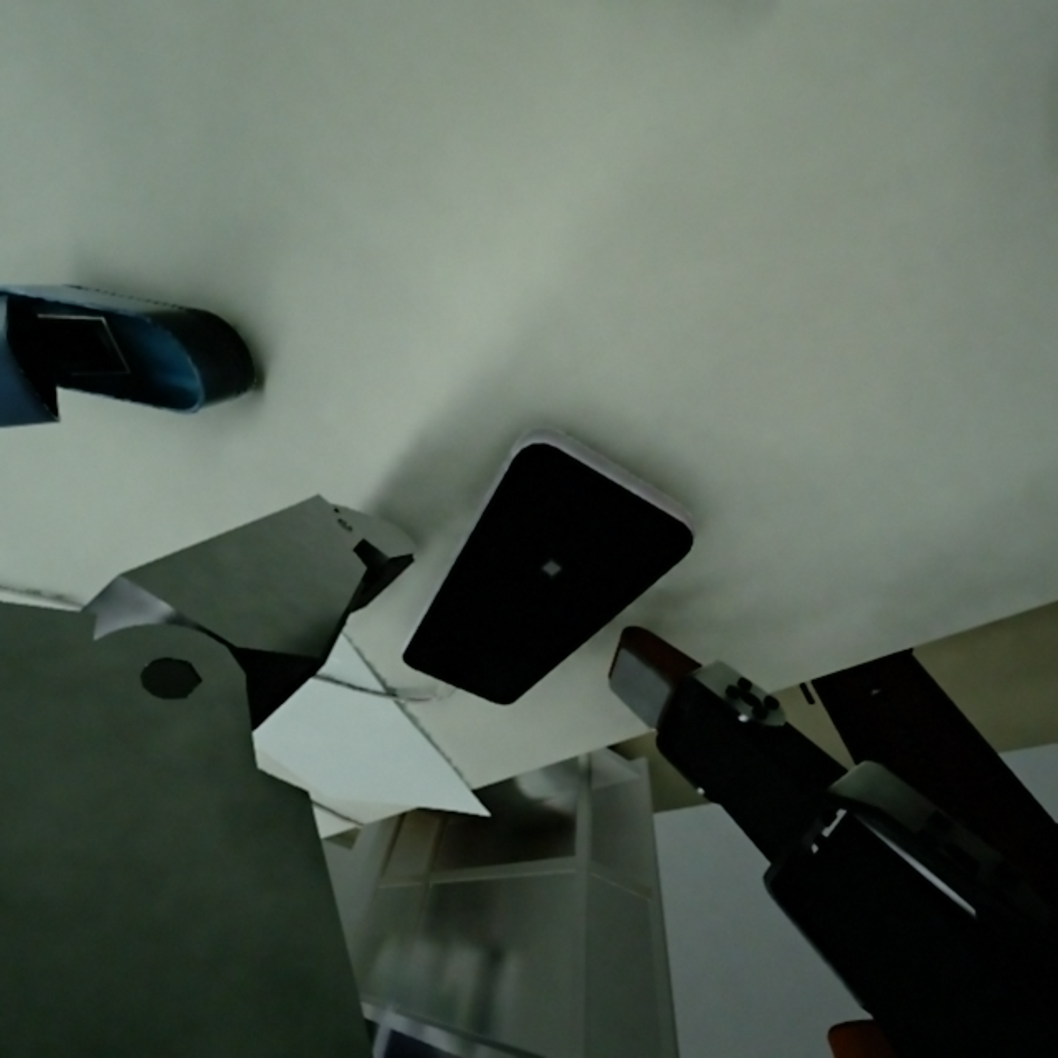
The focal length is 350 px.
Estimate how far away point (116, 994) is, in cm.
2.1
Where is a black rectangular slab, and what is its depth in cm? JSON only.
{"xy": [549, 533], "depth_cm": 12.3}
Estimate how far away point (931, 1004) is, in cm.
6.8
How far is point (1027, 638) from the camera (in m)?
1.02
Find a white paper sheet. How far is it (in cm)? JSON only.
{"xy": [366, 729], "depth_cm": 28.3}
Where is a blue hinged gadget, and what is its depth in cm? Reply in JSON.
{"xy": [103, 354], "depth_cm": 11.4}
